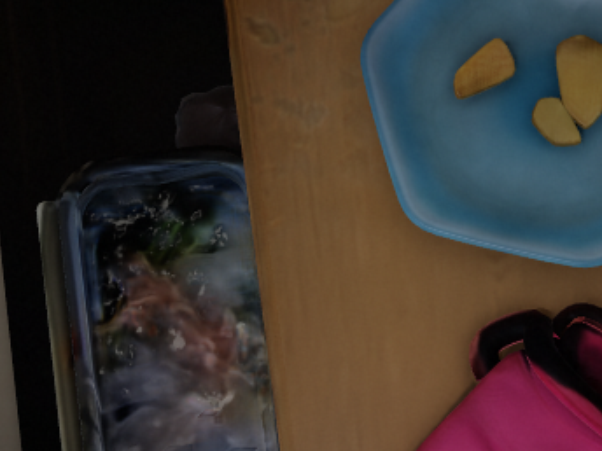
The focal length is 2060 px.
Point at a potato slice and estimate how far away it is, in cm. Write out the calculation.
Pixel: (585, 93)
Edge pixels: (585, 35), (585, 129)
Span in the image = 129 - 35 = 94 px
Actual span ≈ 5.6 cm
Depth = focal length × actual span / span in the image = 2060 × 5.6 / 94 = 122.7 cm
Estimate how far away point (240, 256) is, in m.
1.322
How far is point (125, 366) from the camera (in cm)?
131.7
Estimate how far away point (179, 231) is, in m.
1.327
